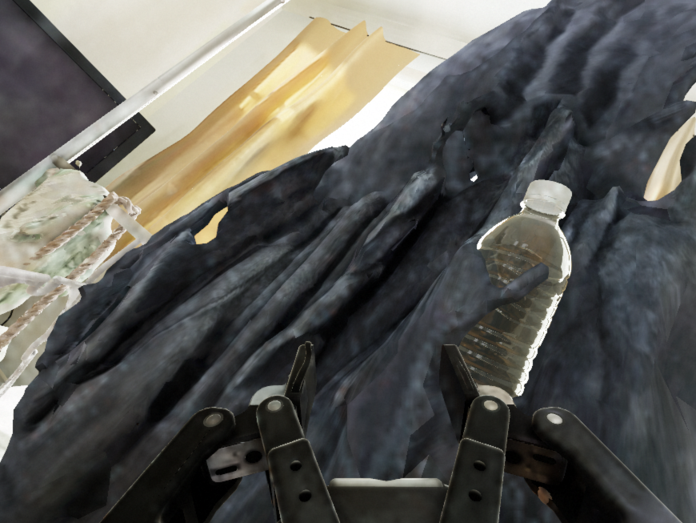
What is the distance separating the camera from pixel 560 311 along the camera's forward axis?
0.23 meters

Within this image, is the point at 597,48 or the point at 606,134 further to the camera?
the point at 597,48

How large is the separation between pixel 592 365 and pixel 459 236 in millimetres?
171

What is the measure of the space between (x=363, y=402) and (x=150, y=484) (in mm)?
184

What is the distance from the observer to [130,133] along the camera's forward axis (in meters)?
1.57

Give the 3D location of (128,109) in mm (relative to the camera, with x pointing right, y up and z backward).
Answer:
(-390, 271, -680)

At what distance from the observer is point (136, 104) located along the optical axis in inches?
26.98

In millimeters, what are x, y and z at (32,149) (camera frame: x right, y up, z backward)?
(-1144, 406, -1397)

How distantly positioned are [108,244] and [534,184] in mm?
536

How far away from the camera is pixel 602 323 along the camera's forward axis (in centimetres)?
21.1

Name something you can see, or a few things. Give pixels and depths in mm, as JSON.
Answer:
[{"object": "clothes rack", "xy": [138, 103], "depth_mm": 687}]

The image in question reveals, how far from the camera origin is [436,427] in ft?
0.71

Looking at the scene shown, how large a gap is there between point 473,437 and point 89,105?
1.82 m

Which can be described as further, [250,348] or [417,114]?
[417,114]

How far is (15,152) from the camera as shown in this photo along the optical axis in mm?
1371

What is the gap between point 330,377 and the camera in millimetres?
310

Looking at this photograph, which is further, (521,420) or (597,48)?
(597,48)

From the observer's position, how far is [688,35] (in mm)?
370
